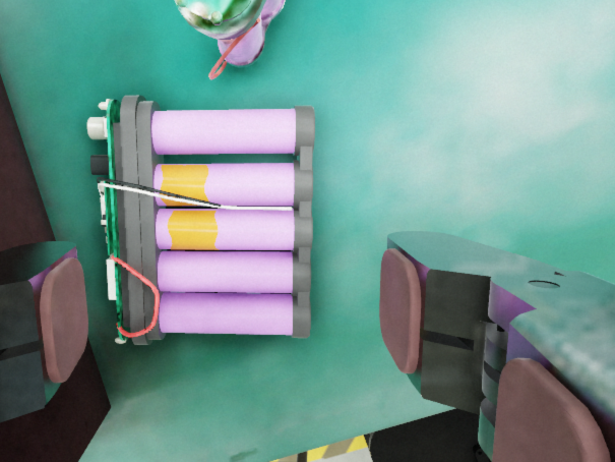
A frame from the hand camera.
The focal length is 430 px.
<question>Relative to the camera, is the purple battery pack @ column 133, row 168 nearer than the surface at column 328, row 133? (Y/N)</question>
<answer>Y.</answer>
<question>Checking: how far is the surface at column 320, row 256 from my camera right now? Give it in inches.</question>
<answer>About 8.3in.</answer>
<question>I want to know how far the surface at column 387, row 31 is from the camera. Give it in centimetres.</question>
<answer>About 19.7cm.</answer>
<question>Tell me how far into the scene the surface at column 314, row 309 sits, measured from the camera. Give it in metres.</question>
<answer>Roughly 0.216m from the viewpoint.</answer>
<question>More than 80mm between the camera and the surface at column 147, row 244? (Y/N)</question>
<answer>Y.</answer>
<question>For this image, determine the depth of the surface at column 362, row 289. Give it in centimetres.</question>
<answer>It's about 21.7cm away.</answer>
